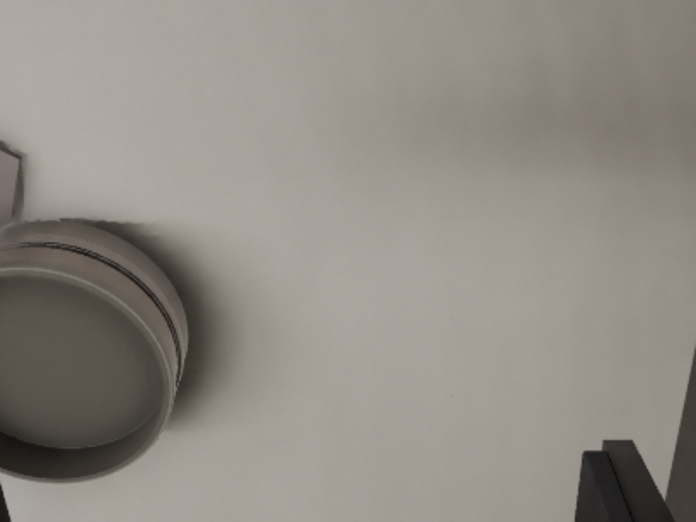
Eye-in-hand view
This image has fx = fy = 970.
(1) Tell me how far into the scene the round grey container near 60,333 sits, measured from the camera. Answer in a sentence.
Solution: The range from the camera to the round grey container near 60,333 is 261 mm.
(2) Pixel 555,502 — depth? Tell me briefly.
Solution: The camera sees pixel 555,502 at a depth of 308 mm.
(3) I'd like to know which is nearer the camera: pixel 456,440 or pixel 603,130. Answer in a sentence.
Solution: When pixel 456,440 and pixel 603,130 are compared by distance to the camera, the closer is pixel 603,130.
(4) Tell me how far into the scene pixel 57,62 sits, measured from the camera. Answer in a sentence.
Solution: From the look of it, pixel 57,62 is 241 mm from the camera.
